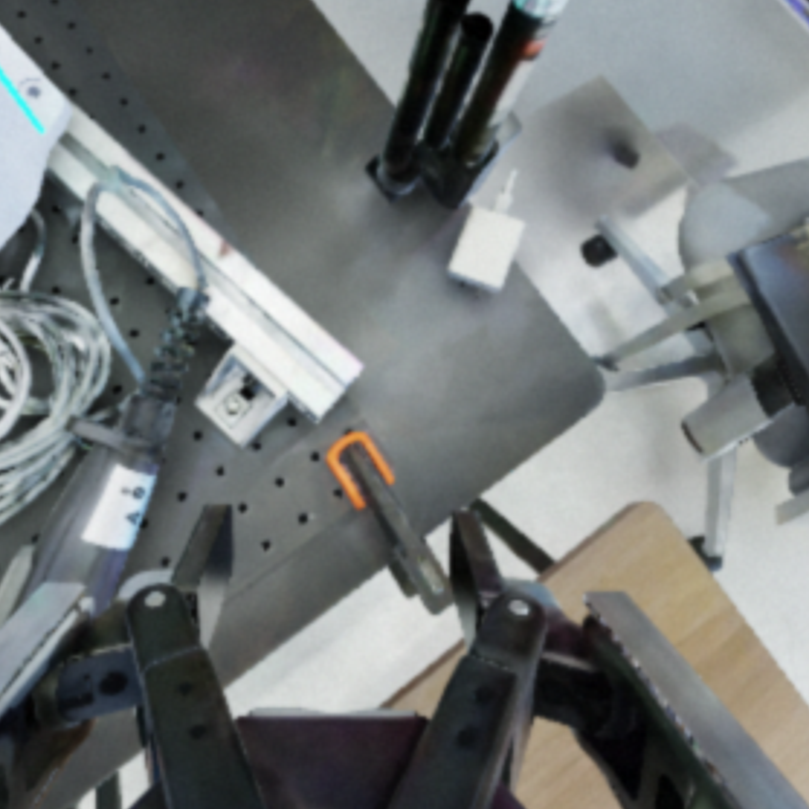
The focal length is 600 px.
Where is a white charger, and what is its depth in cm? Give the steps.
Pixel: (491, 253)
Edge pixels: (464, 223), (518, 244)
Apparent size = √((518 - 464)² + (244 - 223)²) = 58 px
Physical size ≈ 3.8 cm
Distance from the camera = focal length × physical size / apparent size = 600 × 3.8 / 58 = 39.3 cm
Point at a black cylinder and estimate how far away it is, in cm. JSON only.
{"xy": [76, 537], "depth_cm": 29.4}
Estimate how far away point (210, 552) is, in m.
0.15
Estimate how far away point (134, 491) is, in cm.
30.5
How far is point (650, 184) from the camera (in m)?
1.40
